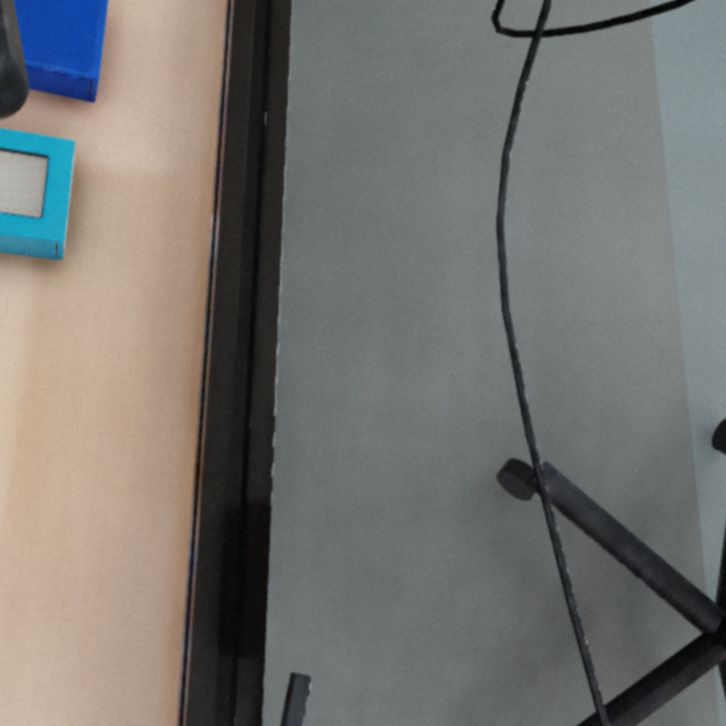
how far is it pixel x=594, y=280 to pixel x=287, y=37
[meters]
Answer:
1.16 meters
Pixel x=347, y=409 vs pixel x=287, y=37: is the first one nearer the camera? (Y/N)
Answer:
N
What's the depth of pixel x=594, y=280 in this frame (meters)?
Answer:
1.41 meters
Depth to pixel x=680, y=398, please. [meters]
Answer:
1.39 meters
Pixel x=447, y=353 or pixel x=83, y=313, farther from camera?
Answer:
pixel x=447, y=353
